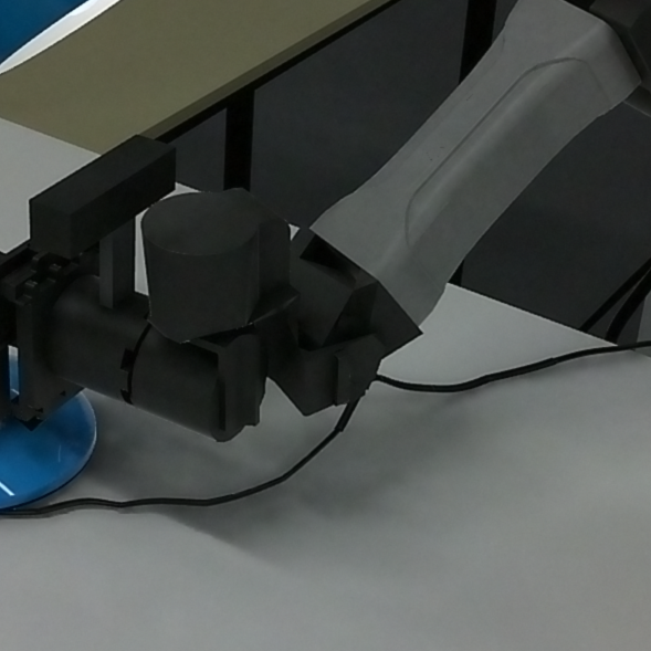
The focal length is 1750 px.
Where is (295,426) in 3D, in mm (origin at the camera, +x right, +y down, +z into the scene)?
(-18, 59, 1027)

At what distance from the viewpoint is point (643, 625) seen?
0.907 metres

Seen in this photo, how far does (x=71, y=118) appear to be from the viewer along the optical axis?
1456 mm

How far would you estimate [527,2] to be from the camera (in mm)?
935

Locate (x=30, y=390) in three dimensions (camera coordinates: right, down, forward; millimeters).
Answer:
(-154, 34, 909)

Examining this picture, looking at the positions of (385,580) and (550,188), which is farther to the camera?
(550,188)

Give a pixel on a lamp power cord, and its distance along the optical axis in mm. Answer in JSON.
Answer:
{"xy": [271, 483], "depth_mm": 962}

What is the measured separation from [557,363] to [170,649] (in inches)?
13.39

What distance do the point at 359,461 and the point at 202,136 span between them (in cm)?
197.4

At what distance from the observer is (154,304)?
844 millimetres

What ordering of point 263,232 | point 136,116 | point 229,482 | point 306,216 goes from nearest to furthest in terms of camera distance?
point 263,232 < point 229,482 < point 136,116 < point 306,216

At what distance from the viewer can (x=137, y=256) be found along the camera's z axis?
3.838 feet

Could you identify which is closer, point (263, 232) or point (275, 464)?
point (263, 232)

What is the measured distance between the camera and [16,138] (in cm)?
129.7

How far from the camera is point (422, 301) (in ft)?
3.013

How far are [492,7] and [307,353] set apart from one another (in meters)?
1.199

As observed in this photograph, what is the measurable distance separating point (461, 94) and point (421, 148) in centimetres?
3.7

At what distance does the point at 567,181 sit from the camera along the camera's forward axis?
2.870 meters
